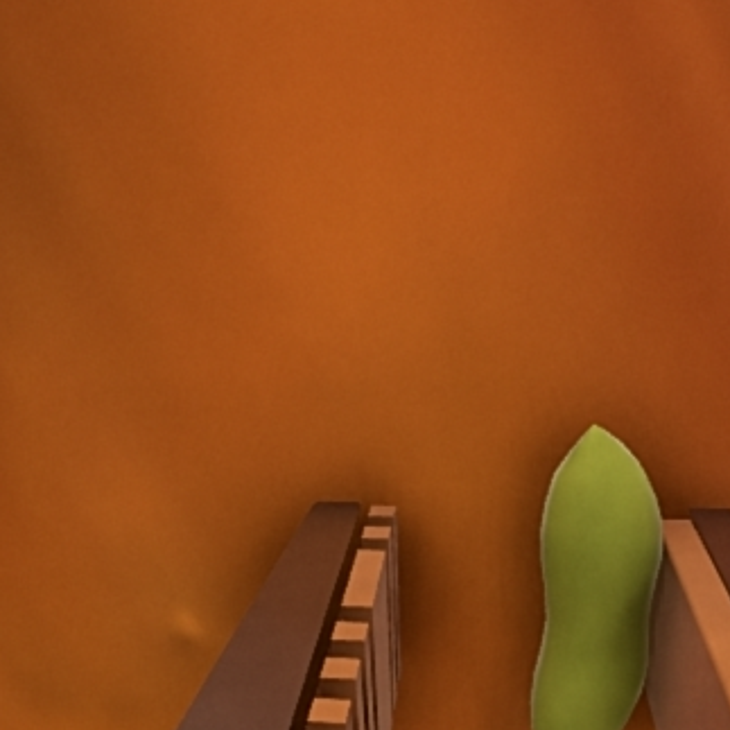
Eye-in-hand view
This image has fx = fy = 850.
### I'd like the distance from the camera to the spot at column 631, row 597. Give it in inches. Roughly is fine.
2

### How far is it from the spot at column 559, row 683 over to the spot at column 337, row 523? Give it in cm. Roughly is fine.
2

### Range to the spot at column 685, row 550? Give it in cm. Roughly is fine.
6

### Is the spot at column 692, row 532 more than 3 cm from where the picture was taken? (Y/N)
Y

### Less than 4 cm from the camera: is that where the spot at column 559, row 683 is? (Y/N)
N

